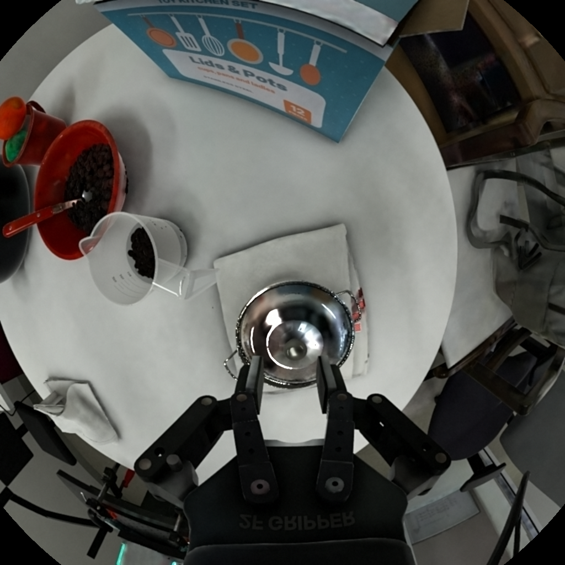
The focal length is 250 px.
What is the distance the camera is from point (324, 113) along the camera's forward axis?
0.172m

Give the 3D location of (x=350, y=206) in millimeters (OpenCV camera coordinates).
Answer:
(71, -80, 246)

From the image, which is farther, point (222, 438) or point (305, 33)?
point (222, 438)

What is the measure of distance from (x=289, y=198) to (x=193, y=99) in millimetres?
169

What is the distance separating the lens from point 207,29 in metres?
0.102

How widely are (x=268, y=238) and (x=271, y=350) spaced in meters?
0.121

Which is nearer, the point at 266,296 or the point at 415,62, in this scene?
the point at 266,296

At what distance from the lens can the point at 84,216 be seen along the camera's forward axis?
23.0 centimetres

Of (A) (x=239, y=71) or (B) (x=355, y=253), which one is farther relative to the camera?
(B) (x=355, y=253)

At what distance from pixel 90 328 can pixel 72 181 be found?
21.3 cm

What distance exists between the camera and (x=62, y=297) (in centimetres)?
28.1

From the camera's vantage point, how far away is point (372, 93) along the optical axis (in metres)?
0.213

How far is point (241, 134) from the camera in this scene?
23.0 centimetres

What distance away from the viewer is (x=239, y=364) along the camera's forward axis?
0.277 meters

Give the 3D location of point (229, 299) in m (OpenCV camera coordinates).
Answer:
(-0.056, 0.018, 0.257)

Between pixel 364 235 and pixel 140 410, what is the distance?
422 mm

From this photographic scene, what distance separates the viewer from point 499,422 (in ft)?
1.988
